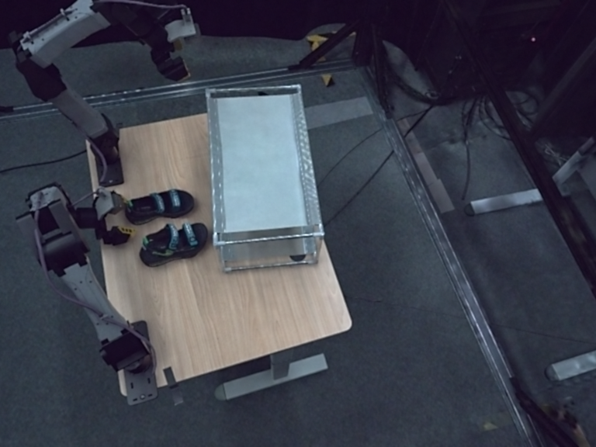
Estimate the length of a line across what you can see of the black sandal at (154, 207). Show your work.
Actual size ≈ 18.9 cm
Opposite edges: (124, 213), (193, 200)
Size in pixels = sqrt((193 - 124)^2 + (213 - 200)^2) = 70 px
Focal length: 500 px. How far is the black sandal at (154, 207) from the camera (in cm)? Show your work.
Depth = focal length * actual size / size in pixels = 500 * 18.9 / 70 = 135.0 cm
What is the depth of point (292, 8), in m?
2.47
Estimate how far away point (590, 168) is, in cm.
210.1
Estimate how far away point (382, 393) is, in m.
1.89
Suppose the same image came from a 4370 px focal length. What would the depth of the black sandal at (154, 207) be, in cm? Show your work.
Depth = focal length * actual size / size in pixels = 4370 * 18.9 / 70 = 1179.9 cm
